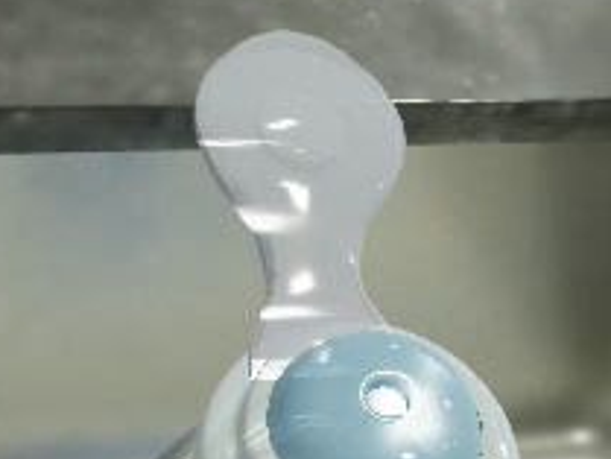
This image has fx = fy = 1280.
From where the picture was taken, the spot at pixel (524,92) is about 0.292 m away.
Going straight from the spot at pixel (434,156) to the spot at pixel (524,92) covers 0.026 m.
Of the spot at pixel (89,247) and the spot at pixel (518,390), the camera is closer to the spot at pixel (89,247).
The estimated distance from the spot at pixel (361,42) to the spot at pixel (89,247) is 0.079 m.
